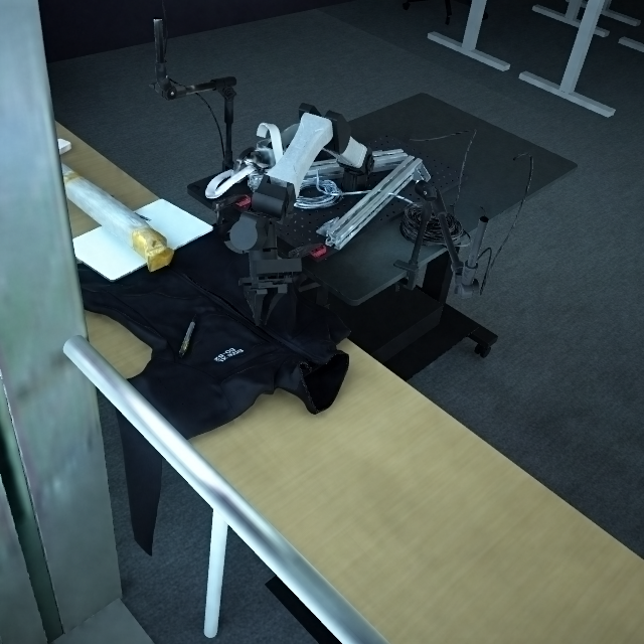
Input: Check which of the white roll at (150, 251) and pixel (495, 359) is farther from the camera.
Output: pixel (495, 359)
Input: Distance of the white roll at (150, 251) relative to pixel (469, 308), in metres? Number only.
Output: 1.57
Input: Estimate how far pixel (585, 627) lies from pixel (495, 359) in the physical scene. (Unit: metres) Number only.
Output: 1.56
Input: Depth comparison between pixel (267, 474) and pixel (599, 308): which is farther?
Output: pixel (599, 308)
Input: How far is pixel (469, 308) from me, looking through this camera, in metres? Number only.
Output: 2.87
Input: the depth at pixel (620, 551), in metres? Number only.
Output: 1.26
Input: please estimate depth for pixel (585, 627)
(Unit: metres) Number only.
Output: 1.15
